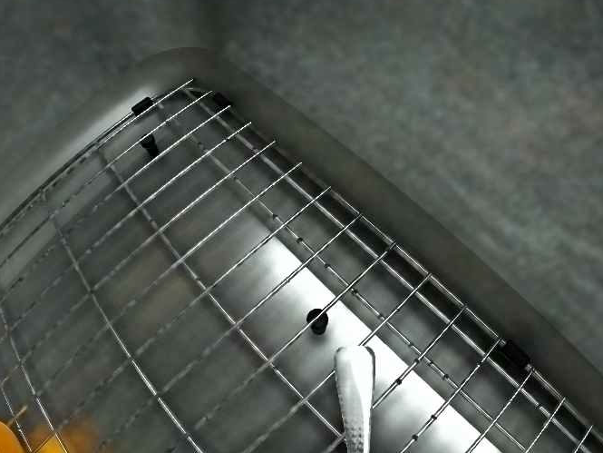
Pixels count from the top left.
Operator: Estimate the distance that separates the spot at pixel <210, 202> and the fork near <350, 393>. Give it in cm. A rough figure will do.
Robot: 16
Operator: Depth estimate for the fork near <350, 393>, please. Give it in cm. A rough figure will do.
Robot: 17
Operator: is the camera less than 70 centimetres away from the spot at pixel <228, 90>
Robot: yes
